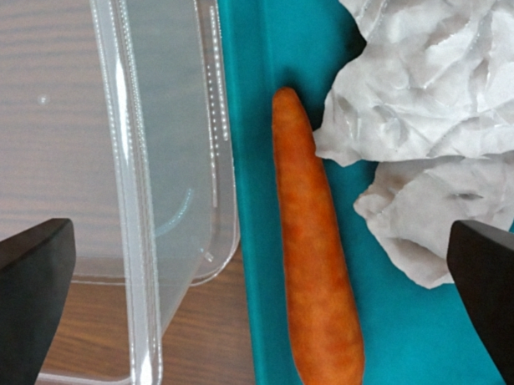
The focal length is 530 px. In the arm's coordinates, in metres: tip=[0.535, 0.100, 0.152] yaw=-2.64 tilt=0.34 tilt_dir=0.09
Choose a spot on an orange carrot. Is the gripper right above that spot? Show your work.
Orange carrot: pixel (339, 335)
Where the gripper would land: (321, 151)
Error right in the picture ~ 0.011 m
Error up in the picture ~ -0.070 m
Picture right, in the arm's axes = (cos(yaw), sin(yaw)) = (cos(-2.64), sin(-2.64)) = (-0.877, -0.481)
Picture up, in the arm's axes = (-sin(yaw), cos(yaw)) = (0.481, -0.877)
Move = error right * picture right + error up * picture up = 0.011 * (-0.877, -0.481) + (-0.070) * (0.481, -0.877) = (-0.043, 0.056) m
Goal = tip + move = (0.535, 0.100) + (-0.043, 0.056) = (0.492, 0.156) m
Distance to move = sqrt((-0.043)**2 + 0.056**2) = 0.071 m
Lined up (within 0.02 m)? 0.071 >= 0.02, so no
